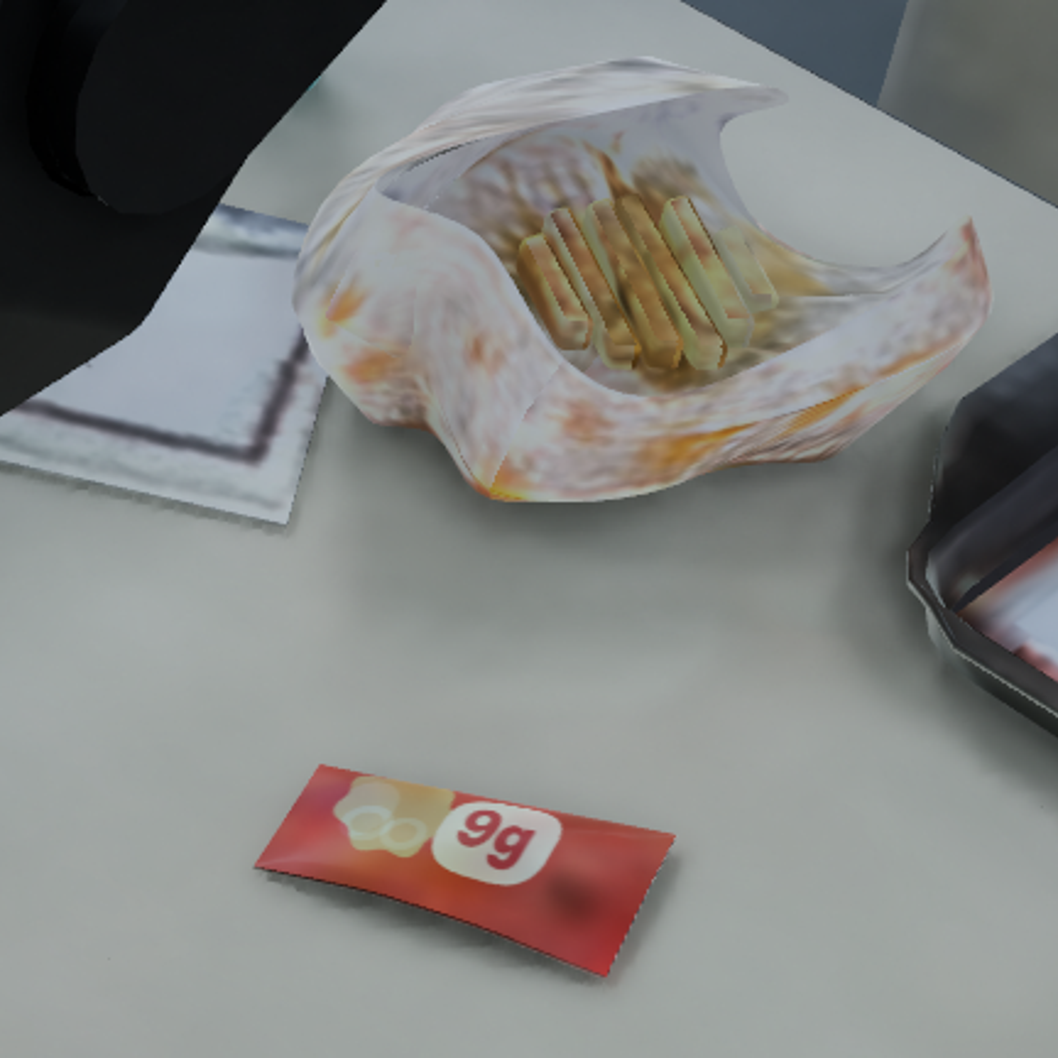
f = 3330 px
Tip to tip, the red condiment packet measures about 8.3 cm.
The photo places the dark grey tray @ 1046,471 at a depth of 85.3 cm.
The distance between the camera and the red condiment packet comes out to 73.8 cm.
